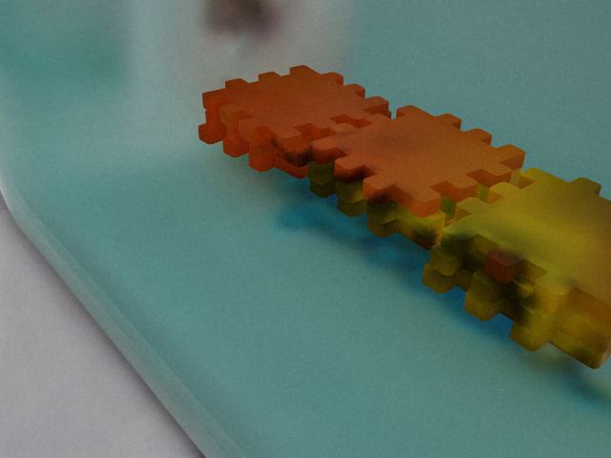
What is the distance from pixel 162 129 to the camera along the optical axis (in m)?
0.25

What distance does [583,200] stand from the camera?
0.625 ft

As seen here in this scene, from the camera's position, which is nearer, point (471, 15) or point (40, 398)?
point (40, 398)

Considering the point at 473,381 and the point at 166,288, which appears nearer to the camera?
the point at 473,381

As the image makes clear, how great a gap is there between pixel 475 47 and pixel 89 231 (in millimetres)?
139

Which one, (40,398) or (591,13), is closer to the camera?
(40,398)

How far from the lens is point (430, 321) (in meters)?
0.17

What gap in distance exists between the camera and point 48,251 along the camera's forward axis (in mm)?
194

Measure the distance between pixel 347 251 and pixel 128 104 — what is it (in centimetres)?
9.5

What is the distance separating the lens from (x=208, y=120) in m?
0.25

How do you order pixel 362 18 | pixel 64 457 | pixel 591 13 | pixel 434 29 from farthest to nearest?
pixel 362 18 → pixel 434 29 → pixel 591 13 → pixel 64 457

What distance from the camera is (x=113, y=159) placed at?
9.16 inches

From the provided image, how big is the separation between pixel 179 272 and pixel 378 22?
14.1 cm

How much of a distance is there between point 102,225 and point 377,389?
0.309 feet

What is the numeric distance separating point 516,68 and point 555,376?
0.11m

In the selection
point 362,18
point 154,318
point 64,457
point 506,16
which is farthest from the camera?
point 362,18

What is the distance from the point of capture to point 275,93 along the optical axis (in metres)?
0.25

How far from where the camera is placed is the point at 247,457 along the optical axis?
0.13 meters

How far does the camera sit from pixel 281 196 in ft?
0.73

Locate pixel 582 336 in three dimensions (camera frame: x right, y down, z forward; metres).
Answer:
(0.061, 0.024, 0.157)

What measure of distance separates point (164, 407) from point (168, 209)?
74 mm

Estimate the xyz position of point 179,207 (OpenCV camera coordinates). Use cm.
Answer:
(-3.7, -0.6, 21.3)

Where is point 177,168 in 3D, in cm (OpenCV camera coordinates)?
(-4.3, -2.0, 23.7)
